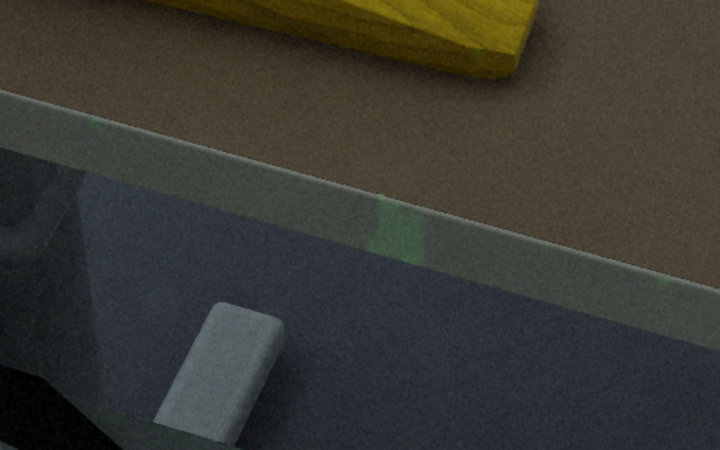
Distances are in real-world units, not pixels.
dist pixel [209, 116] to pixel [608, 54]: 0.3 feet
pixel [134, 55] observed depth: 1.4 feet
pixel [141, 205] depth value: 5.2 feet
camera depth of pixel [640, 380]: 4.9 feet
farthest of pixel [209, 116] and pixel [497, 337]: pixel [497, 337]
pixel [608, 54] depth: 1.4 feet
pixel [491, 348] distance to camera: 4.9 feet
